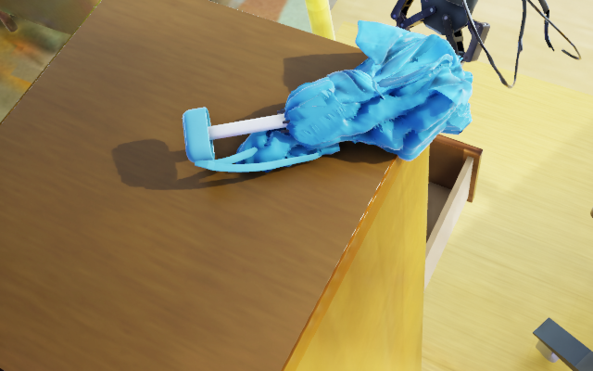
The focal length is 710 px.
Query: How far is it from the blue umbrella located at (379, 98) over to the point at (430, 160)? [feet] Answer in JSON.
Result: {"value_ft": 2.4}
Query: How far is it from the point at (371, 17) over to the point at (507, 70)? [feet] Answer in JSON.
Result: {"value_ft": 1.8}
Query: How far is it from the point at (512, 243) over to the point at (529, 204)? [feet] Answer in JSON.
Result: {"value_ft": 0.5}
